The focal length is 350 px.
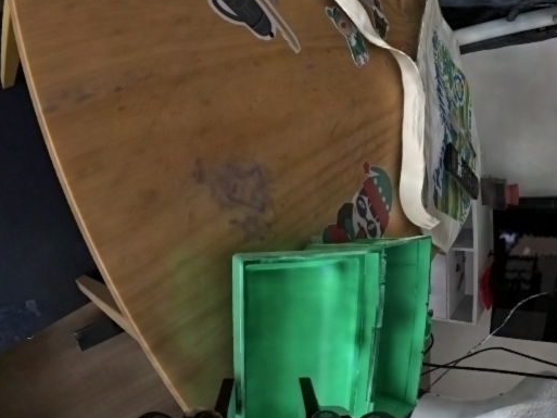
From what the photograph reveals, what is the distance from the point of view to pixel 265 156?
20.7 cm

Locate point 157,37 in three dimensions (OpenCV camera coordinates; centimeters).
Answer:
(-6.0, -8.6, 15.6)

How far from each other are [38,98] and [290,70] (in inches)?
6.21

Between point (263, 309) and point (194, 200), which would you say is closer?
point (194, 200)

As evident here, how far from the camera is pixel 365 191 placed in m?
0.284

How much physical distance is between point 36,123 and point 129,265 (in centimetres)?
55.8

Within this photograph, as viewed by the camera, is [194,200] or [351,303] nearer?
[194,200]

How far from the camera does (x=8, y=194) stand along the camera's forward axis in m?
0.492

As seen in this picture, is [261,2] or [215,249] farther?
[261,2]

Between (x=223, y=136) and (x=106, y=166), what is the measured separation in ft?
0.219

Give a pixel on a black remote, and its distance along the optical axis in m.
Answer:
(465, 176), 0.429 m

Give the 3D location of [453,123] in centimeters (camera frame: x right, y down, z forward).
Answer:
(22.3, -10.7, 40.3)

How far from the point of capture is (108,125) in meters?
0.141

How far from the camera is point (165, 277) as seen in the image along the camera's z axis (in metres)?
0.162

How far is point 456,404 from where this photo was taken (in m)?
0.436

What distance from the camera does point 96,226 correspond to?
0.454 feet

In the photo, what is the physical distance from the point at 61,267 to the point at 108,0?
0.574 metres

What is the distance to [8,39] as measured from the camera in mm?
310

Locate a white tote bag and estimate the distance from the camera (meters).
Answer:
(441, 76), 0.432 meters
